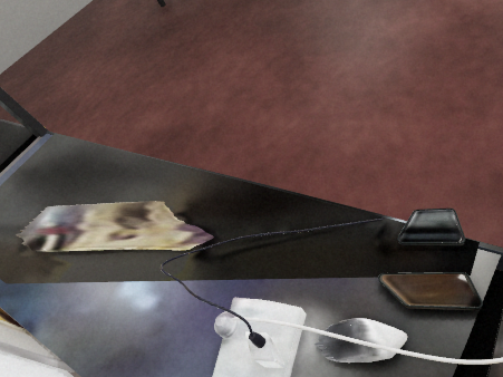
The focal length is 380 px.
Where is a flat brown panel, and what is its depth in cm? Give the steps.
Location: (429, 288)
Opposite edges: (386, 288), (477, 291)
Size in the image = √((477 - 386)² + (291 - 288)²) = 91 px
Real size ≈ 11.6 cm
Depth = focal length · real size / size in the image = 380 · 11.6 / 91 = 48.4 cm
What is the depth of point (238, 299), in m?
0.573
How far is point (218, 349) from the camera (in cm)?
56.5
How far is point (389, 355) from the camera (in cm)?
47.3
